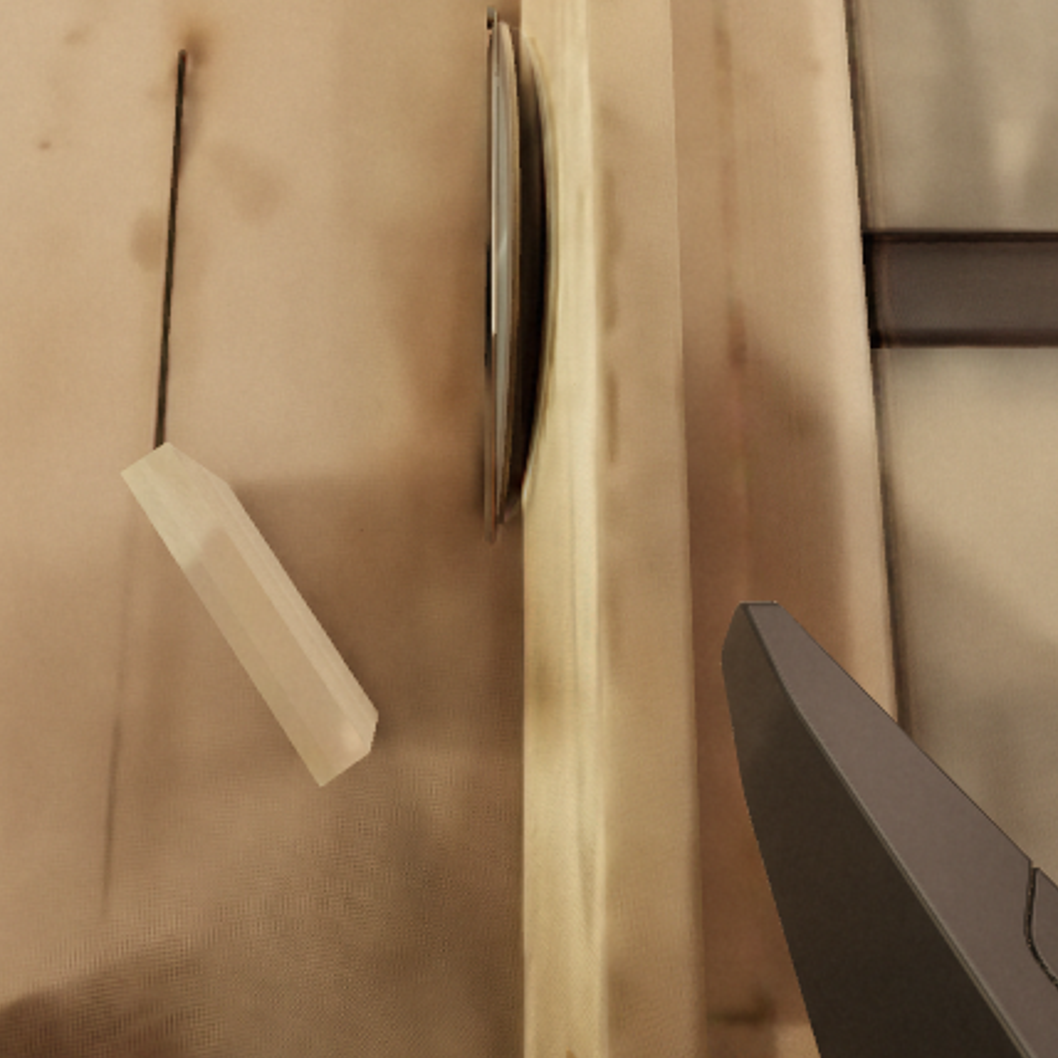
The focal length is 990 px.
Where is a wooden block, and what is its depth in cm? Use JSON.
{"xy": [307, 690], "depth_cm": 27.2}
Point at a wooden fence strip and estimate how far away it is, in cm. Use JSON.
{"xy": [596, 280], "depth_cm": 31.0}
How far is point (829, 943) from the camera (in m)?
0.089
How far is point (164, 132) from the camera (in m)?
0.409
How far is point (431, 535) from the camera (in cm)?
37.7
